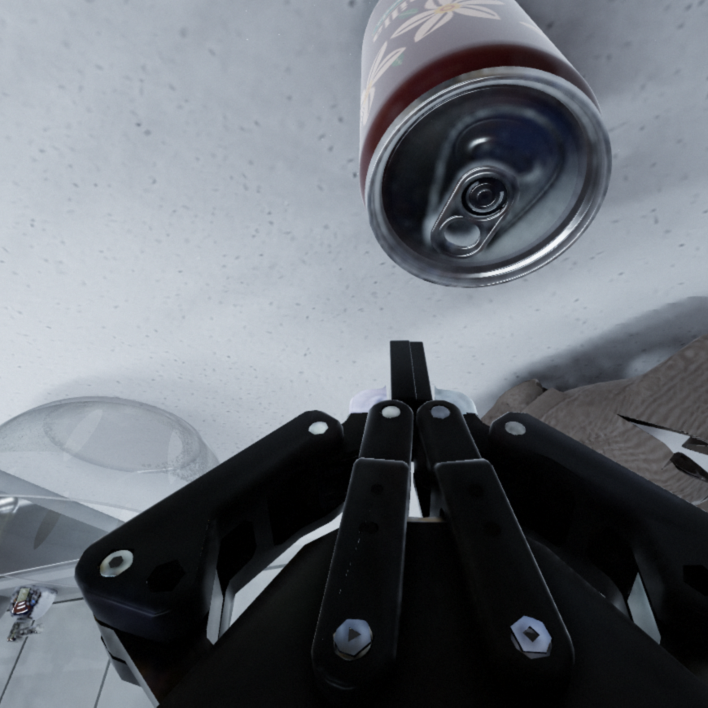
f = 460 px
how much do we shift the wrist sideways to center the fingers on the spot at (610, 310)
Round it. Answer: right 13 centimetres
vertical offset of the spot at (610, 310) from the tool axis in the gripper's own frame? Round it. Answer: down 3 centimetres
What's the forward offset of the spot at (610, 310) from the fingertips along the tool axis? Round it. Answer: about 11 centimetres
